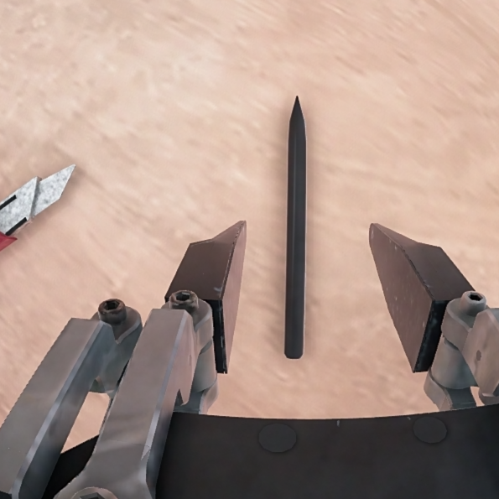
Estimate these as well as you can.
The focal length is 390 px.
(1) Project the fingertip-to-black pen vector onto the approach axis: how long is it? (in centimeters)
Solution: about 4.1 cm
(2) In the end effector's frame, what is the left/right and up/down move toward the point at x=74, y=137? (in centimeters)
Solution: left 12.1 cm, up 2.3 cm
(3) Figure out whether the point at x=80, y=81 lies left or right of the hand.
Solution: left
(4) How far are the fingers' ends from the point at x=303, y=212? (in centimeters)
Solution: about 4.3 cm
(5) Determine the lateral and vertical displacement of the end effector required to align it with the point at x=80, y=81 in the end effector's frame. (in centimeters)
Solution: left 12.2 cm, up 5.3 cm
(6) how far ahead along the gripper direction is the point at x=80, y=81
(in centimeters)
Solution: about 8.3 cm
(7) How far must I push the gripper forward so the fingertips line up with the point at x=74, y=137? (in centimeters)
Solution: about 6.7 cm
